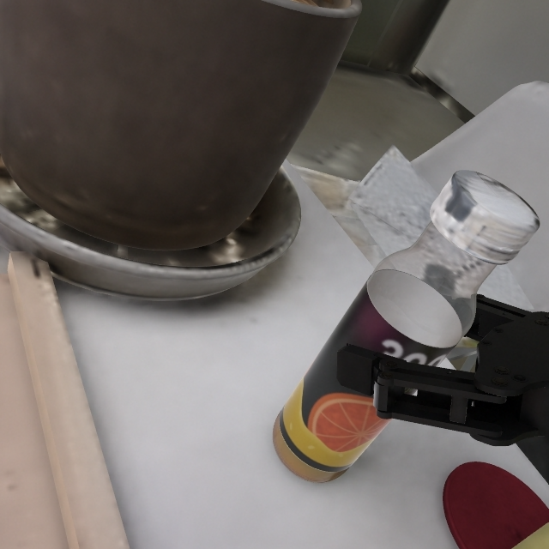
Question: Does the spot at pixel (68,488) fall at a range of less than 0.2 m from the camera? (Y/N)
Answer: N.

Question: Does the spot at pixel (535,244) lie beyond 2.3 m of the camera? (Y/N)
Answer: N.

Question: Tell me how far into the scene the spot at pixel (380,250) sits, measured from the camera. Roughly is fine.
Answer: The camera is 1.07 m from the spot at pixel (380,250).

Question: I'm trying to tell which is farther from the camera, the spot at pixel (543,127) or the spot at pixel (522,518).
Answer: The spot at pixel (543,127) is the farther one.

